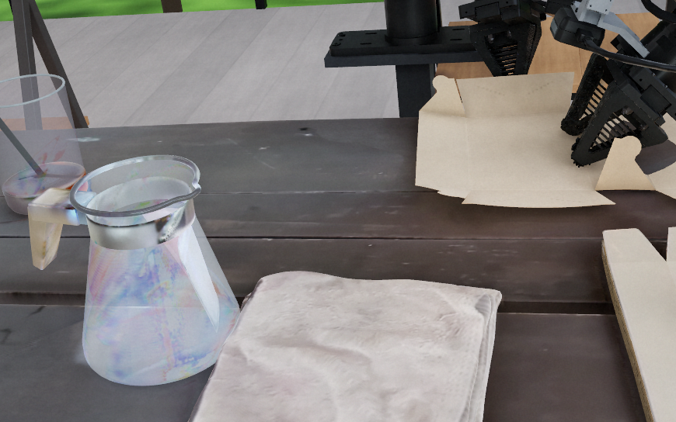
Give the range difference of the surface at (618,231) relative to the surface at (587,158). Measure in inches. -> approximately -5.3 inches
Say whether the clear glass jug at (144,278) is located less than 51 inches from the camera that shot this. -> yes
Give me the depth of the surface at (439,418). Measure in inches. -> approximately 21.9 inches
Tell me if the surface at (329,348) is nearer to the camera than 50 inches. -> yes
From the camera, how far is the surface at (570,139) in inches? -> approximately 35.9 inches
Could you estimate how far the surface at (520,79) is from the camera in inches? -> approximately 39.5 inches
